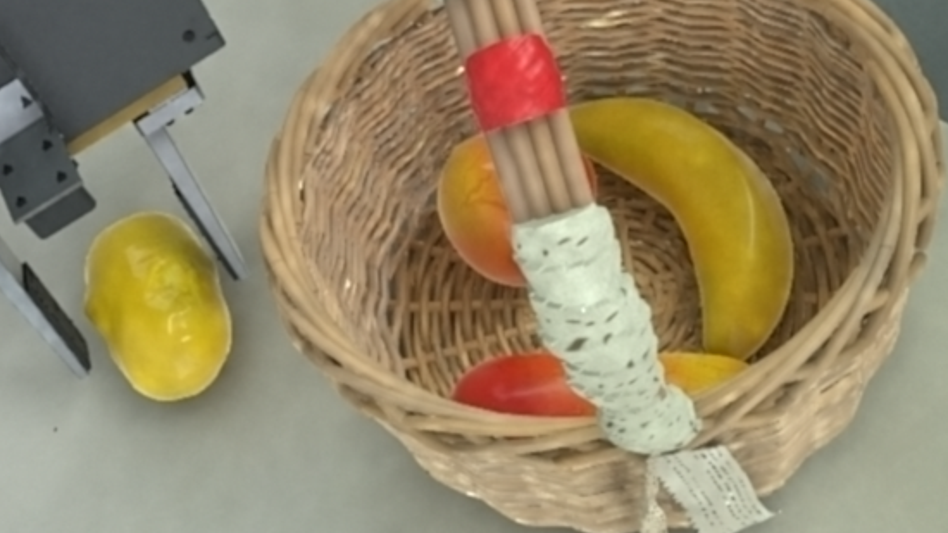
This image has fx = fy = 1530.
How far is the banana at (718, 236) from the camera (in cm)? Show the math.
Real size ~ 9.7 cm
Edges: (632, 98), (775, 327)
Size in the image = sqrt((775 - 632)**2 + (327 - 98)**2) = 270 px
Distance from the camera = focal length * real size / size in the image = 1530 * 9.7 / 270 = 55.0 cm
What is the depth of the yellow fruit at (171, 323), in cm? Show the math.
Real size ~ 7.4 cm
Edges: (110, 227), (210, 383)
Size in the image = sqrt((210 - 110)**2 + (383 - 227)**2) = 185 px
Distance from the camera = focal length * real size / size in the image = 1530 * 7.4 / 185 = 61.2 cm
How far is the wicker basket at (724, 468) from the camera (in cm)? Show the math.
Real size ~ 20.0 cm
Edges: (310, 73), (880, 365)
Size in the image = sqrt((880 - 310)**2 + (365 - 73)**2) = 640 px
Distance from the camera = focal length * real size / size in the image = 1530 * 20.0 / 640 = 47.8 cm
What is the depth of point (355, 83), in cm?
53.3
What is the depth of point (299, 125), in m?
0.508
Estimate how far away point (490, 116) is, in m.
0.333
